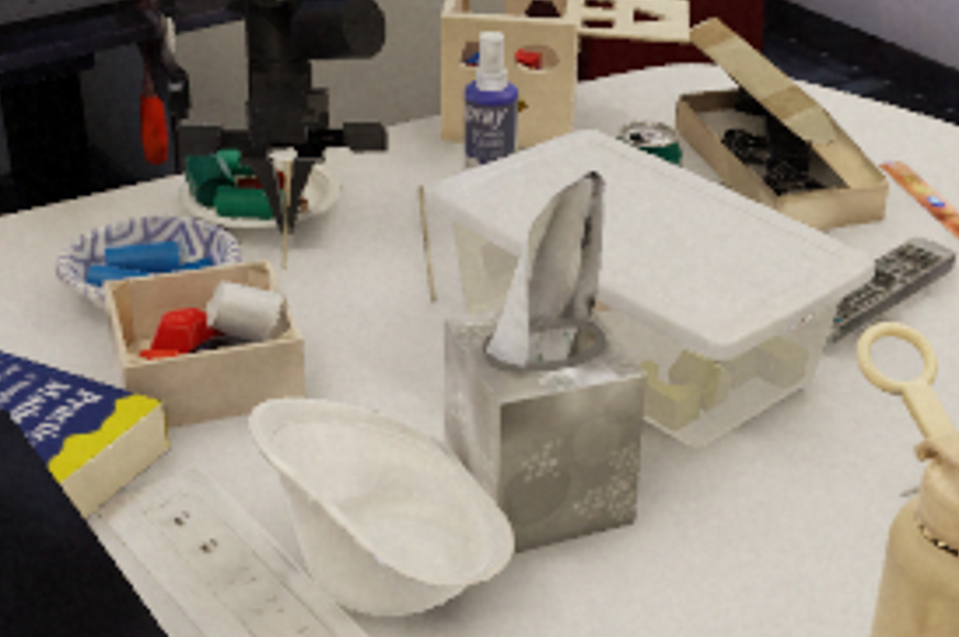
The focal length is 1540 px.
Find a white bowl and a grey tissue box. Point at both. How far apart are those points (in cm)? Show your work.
White bowl: at (351, 481), depth ≈ 108.9 cm
Grey tissue box: at (551, 456), depth ≈ 105.1 cm
Gap across the image ≈ 14.5 cm
Depth gap = 108.9 - 105.1 = 3.8 cm
Straight-line distance = sqrt(gap across the image^2 + depth gap^2) = sqrt(14.5^2 + 3.8^2) = 15.0 cm
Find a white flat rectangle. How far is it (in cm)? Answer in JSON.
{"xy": [278, 610], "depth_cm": 101.3}
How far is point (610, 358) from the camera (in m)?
1.067
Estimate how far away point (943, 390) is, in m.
1.305
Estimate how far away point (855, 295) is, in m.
1.386
